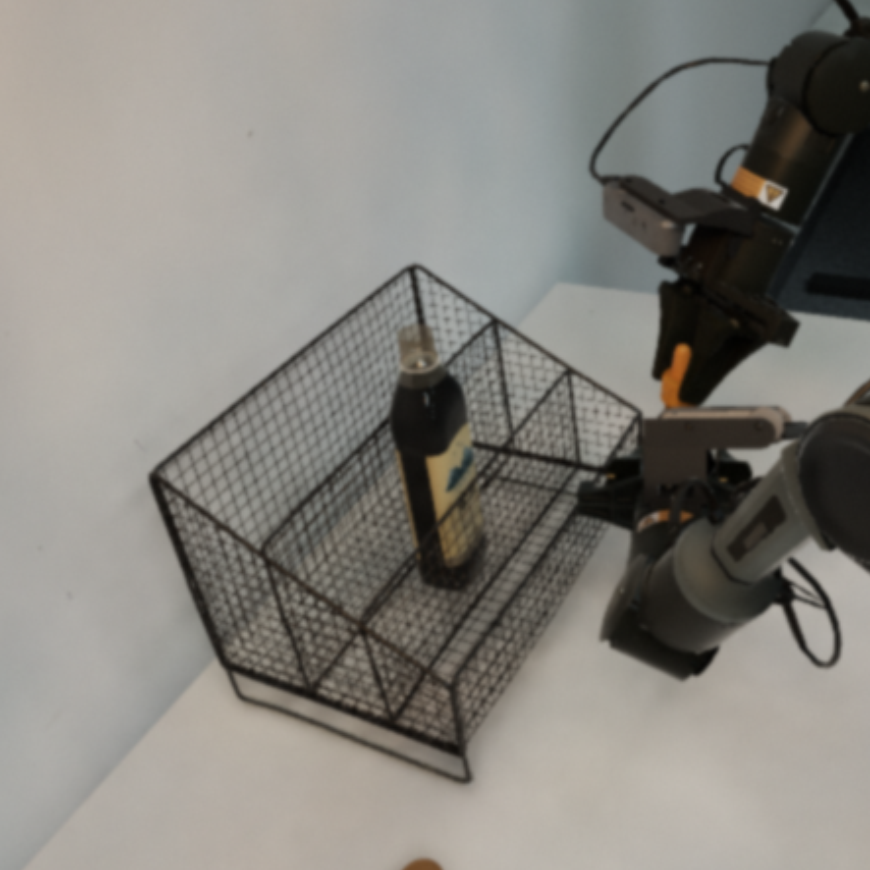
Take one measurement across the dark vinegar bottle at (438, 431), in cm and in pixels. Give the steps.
True size ≈ 6.4 cm
Edge pixels: (392, 438), (469, 428)
Size in pixels = √((469 − 392)² + (438 − 428)²) = 78 px
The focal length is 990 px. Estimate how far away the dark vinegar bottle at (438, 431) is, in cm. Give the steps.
Depth = focal length × true size ÷ size in pixels = 990 × 6.4 ÷ 78 = 81.2 cm
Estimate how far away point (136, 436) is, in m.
0.742
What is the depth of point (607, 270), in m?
1.589
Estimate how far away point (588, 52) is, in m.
1.352
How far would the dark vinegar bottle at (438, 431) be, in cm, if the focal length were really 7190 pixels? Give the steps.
Depth = focal length × true size ÷ size in pixels = 7190 × 6.4 ÷ 78 = 589.9 cm
